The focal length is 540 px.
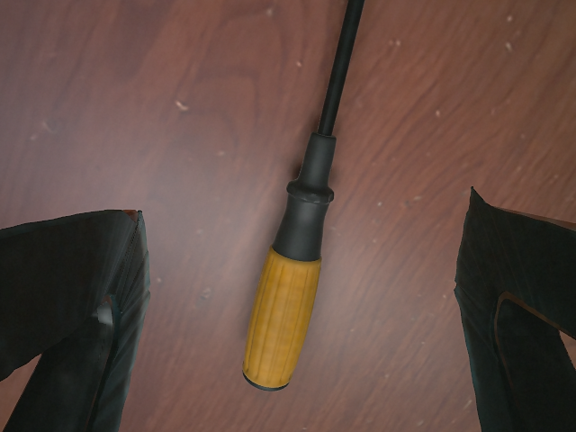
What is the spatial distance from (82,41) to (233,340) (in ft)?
0.409

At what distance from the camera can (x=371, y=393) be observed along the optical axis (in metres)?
0.234

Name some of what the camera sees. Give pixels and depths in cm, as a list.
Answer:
- yellow screwdriver [310, 191]: 17.9 cm

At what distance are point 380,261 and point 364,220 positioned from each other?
19mm

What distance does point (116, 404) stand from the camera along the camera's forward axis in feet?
0.222

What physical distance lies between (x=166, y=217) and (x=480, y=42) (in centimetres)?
12.3

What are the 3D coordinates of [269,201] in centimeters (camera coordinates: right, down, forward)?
(-0.7, -0.5, 19.7)

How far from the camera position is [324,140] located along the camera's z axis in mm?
176

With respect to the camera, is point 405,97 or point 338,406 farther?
point 338,406

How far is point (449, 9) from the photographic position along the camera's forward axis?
17.2 centimetres

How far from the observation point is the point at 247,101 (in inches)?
7.18

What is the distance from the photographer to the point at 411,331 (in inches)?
8.71

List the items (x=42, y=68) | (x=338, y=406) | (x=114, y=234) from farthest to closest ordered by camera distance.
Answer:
(x=338, y=406) > (x=42, y=68) > (x=114, y=234)

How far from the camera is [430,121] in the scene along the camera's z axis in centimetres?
18.6

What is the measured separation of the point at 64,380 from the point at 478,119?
0.162m

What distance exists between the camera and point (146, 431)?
0.787 ft

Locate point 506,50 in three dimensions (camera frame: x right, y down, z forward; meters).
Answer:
(0.071, -0.054, 0.177)
